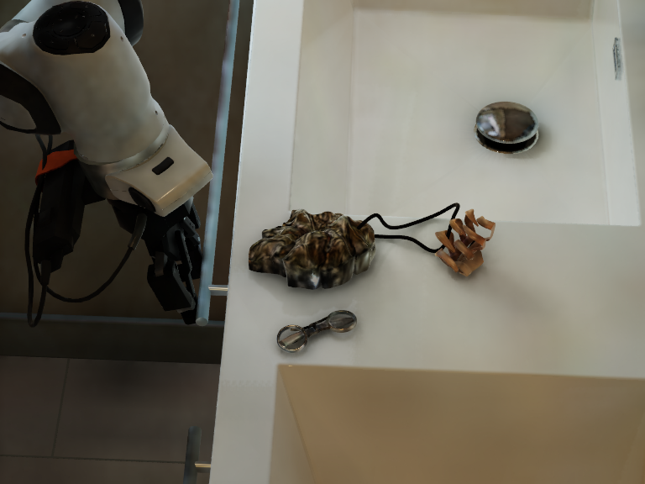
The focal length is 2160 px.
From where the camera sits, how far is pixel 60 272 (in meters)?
3.006

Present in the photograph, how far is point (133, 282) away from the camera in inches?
118.67

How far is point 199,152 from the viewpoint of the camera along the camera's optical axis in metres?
2.843

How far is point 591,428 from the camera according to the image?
6.183 feet

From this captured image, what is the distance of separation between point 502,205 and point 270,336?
0.408m

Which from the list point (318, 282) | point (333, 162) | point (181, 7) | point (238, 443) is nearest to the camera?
point (238, 443)

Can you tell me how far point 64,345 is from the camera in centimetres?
309.0

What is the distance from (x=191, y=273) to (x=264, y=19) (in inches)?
11.03

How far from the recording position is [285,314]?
1926mm

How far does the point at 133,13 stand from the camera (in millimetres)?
2031

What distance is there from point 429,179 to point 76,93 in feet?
1.555

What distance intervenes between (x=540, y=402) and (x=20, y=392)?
1.330 metres

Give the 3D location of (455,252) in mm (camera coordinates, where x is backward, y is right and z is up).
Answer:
(-1970, 121, -10)

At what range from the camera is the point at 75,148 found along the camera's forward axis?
6.567 feet

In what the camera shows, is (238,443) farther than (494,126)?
No

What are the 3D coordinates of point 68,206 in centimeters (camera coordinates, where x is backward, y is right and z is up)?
(-201.8, -23.7, 3.3)

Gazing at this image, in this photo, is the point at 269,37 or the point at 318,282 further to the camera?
the point at 269,37
